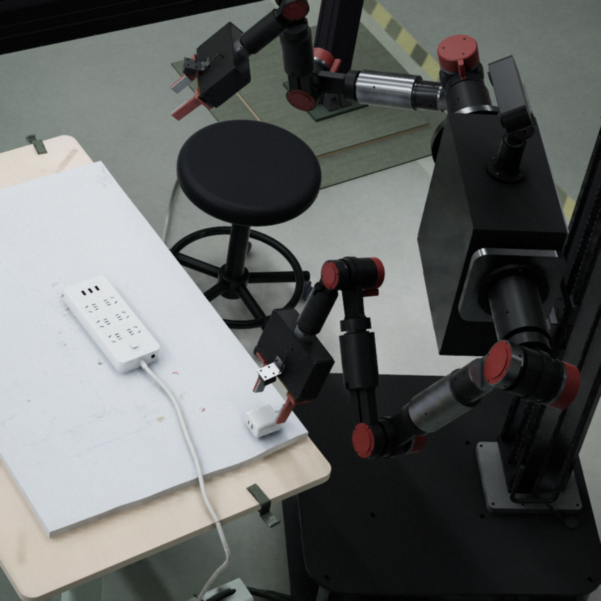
depth of the point at column 340, row 367 - 4.18 metres
distance between the white usb wall charger seen at column 261, row 416 and the point at column 340, row 367 - 1.04 metres
far object the white power strip cord seen at column 195, row 458 vs the stool seen at column 286, row 177 - the stool
range to the point at column 127, row 435 - 3.12 metres
camera-to-white usb wall charger seen at column 261, row 416 distance - 3.15 metres
